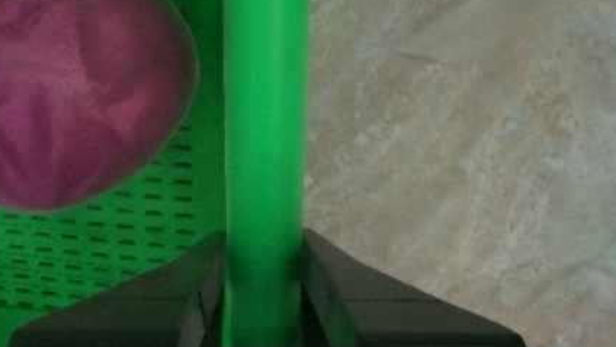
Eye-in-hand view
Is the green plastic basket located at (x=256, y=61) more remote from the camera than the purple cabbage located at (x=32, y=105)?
no
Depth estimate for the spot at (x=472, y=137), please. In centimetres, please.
21.8cm
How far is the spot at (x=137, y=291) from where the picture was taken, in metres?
0.094m
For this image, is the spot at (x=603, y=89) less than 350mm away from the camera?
yes
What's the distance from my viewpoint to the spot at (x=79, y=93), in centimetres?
14.8cm
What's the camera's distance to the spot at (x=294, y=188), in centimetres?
12.3cm
